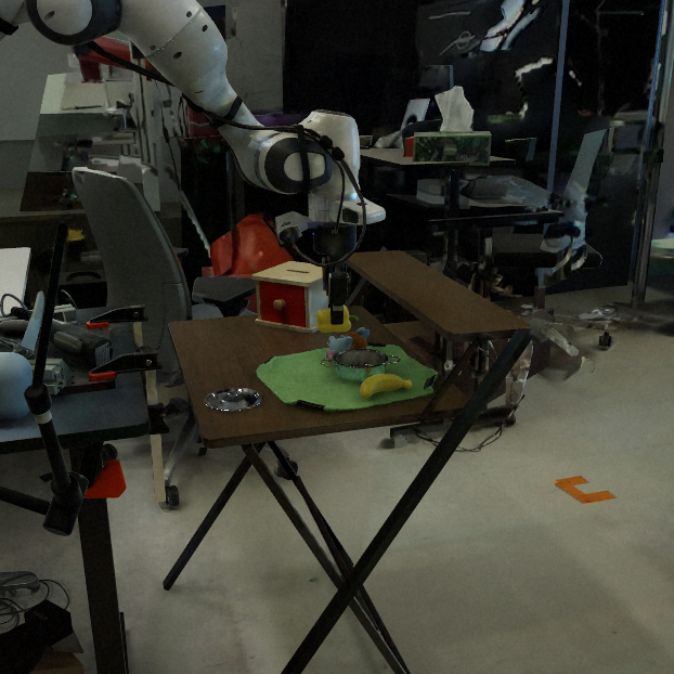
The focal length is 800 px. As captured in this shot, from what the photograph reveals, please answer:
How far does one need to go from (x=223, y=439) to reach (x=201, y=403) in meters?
0.145

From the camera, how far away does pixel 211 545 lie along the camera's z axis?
2182 millimetres

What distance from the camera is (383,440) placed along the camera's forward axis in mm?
2793

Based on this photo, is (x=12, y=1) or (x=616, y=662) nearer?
(x=12, y=1)

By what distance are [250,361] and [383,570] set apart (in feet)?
2.700

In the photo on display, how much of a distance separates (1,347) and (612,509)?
176.6 cm

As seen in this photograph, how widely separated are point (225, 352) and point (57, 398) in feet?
1.486

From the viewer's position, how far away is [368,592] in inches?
78.29

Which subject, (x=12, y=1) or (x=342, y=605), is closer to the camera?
(x=12, y=1)

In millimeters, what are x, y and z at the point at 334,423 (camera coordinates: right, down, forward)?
(-4, 135, 1264)

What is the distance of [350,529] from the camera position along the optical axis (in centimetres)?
225.8

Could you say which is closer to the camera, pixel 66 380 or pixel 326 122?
pixel 66 380

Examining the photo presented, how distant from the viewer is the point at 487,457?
8.757 ft

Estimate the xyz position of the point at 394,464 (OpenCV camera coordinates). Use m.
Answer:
(0.189, 0.416, 2.626)

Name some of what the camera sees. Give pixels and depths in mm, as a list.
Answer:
- yellow banana [373,383]: 1346 mm
- yellow bell pepper [323,322]: 1412 mm

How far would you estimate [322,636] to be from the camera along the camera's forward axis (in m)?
1.340

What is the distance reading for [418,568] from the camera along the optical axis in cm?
208.2

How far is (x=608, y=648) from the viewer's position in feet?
5.889
